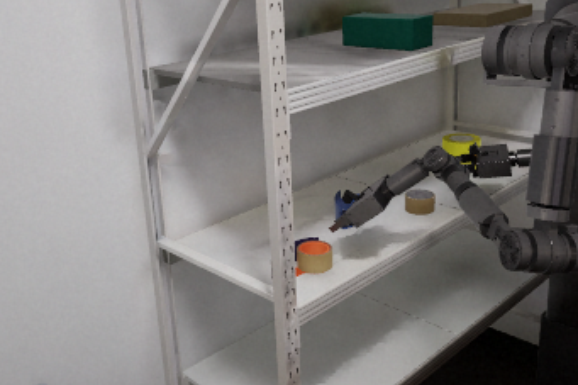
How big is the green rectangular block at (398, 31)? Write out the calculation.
Actual span: about 23.6 cm
Edge pixels: (342, 30), (432, 33)
Span in the image = sqrt((432 - 342)^2 + (33 - 30)^2) = 90 px
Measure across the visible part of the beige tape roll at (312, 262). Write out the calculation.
Actual span: about 8.5 cm
Edge pixels: (296, 256), (332, 256)
Span in the image = 332 - 296 = 36 px
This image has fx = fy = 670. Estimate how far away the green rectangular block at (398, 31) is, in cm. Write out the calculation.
Depth = focal length * actual span / span in the image = 670 * 23.6 / 90 = 175.7 cm
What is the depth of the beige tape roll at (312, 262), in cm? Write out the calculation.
Depth = focal length * actual span / span in the image = 670 * 8.5 / 36 = 158.2 cm
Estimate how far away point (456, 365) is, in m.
2.76
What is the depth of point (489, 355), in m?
2.81
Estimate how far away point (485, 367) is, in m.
2.73
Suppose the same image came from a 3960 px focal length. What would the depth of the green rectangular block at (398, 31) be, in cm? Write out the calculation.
Depth = focal length * actual span / span in the image = 3960 * 23.6 / 90 = 1038.4 cm
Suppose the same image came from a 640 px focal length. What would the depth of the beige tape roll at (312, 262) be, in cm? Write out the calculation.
Depth = focal length * actual span / span in the image = 640 * 8.5 / 36 = 151.1 cm
